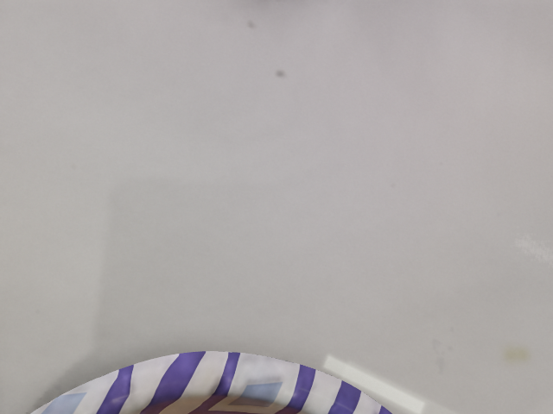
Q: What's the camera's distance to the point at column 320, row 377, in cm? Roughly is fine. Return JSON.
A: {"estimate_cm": 16}
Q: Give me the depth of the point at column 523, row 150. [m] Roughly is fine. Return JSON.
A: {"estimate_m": 0.23}
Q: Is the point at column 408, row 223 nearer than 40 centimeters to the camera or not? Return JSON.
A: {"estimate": true}
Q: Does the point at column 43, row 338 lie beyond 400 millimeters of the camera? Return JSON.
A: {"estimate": false}
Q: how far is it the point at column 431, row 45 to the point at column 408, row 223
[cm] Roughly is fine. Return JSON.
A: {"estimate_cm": 7}
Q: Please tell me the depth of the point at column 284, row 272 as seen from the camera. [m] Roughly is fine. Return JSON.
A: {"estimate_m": 0.20}
